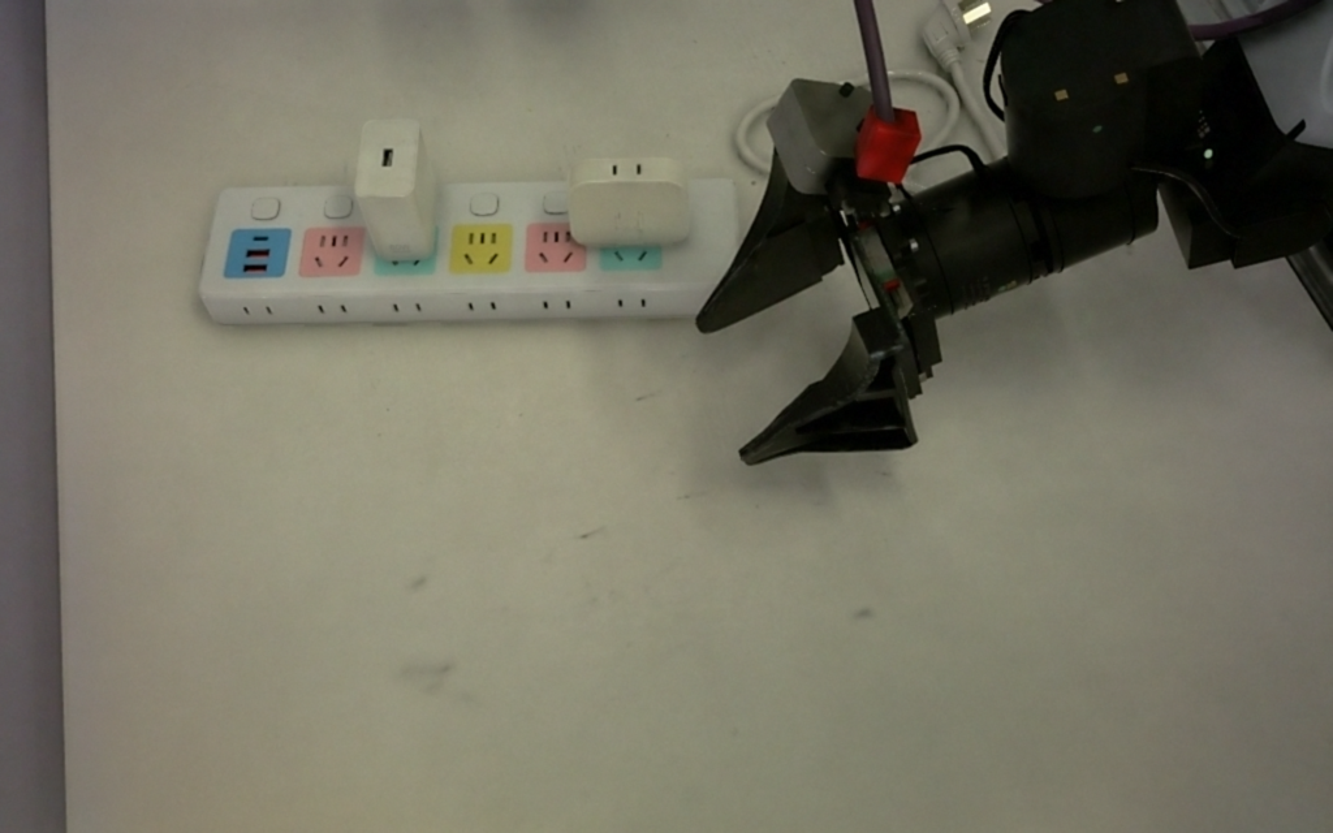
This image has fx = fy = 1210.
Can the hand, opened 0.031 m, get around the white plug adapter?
No.
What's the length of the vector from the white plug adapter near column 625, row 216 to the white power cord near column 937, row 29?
0.267 m.
